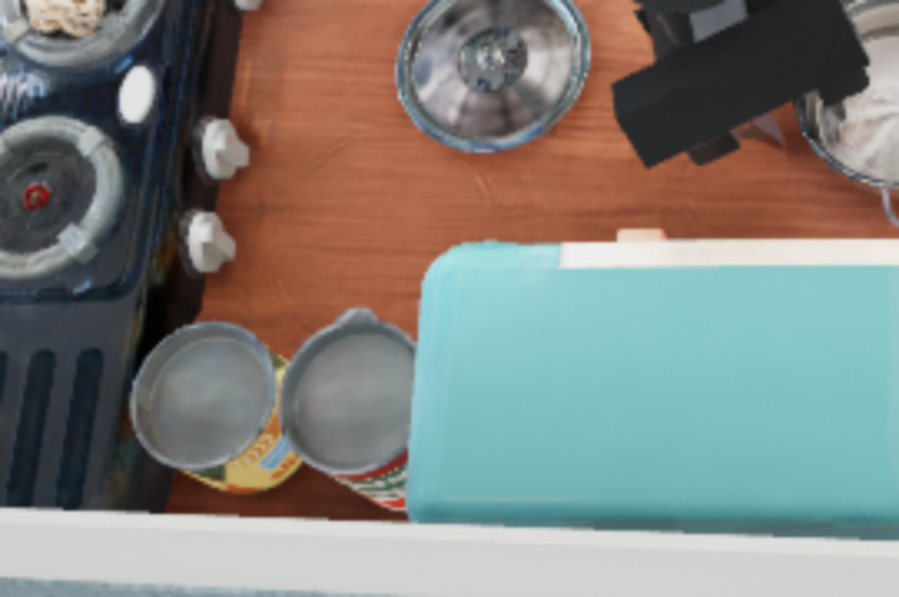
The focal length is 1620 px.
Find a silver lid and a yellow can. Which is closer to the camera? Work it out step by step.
Silver lid: pixel (495, 58), depth ≈ 79.8 cm
Yellow can: pixel (213, 406), depth ≈ 71.2 cm
Depths: 71.2 < 79.8
Closer to the camera: yellow can
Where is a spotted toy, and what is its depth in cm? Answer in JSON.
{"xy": [71, 4], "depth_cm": 77.8}
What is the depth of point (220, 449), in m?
0.70
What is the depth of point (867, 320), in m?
0.57
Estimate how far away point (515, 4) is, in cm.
81.8
